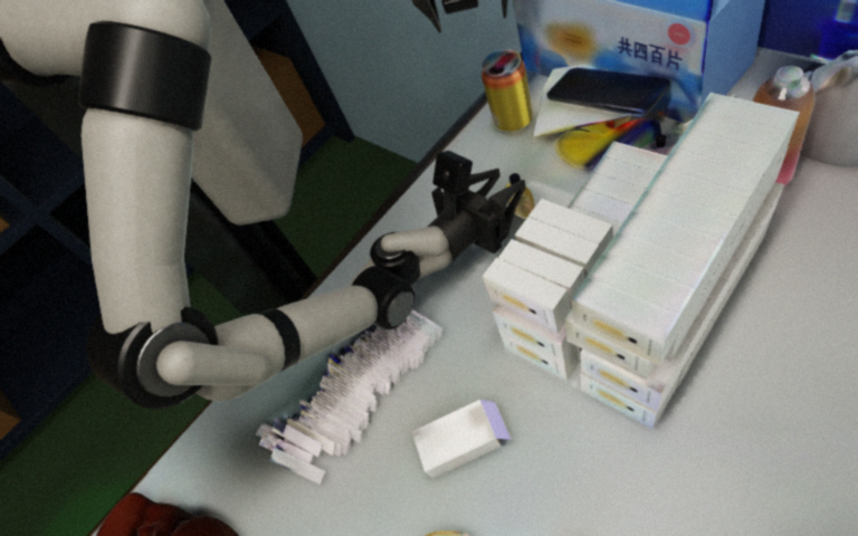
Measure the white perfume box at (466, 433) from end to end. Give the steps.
True size ≈ 10.6 cm
Opposite edges: (420, 455), (502, 417)
Size in the image = √((502 - 420)² + (455 - 417)²) = 90 px
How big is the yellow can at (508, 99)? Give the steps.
True size ≈ 12.6 cm
Opposite edges: (499, 50), (515, 130)
Size in the image = √((515 - 499)² + (130 - 50)²) = 82 px
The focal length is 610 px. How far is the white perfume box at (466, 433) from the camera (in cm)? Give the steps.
Distance from the camera = focal length × true size / size in the image = 610 × 10.6 / 90 = 71.8 cm
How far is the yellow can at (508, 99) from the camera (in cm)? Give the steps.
Distance from the camera = focal length × true size / size in the image = 610 × 12.6 / 82 = 93.7 cm
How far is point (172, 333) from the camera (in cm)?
49.5
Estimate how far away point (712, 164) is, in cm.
60.3
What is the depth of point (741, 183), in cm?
58.1
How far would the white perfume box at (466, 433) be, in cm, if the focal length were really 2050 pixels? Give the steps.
Distance from the camera = focal length × true size / size in the image = 2050 × 10.6 / 90 = 241.4 cm
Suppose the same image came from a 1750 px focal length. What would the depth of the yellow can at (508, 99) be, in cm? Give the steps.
Distance from the camera = focal length × true size / size in the image = 1750 × 12.6 / 82 = 268.9 cm
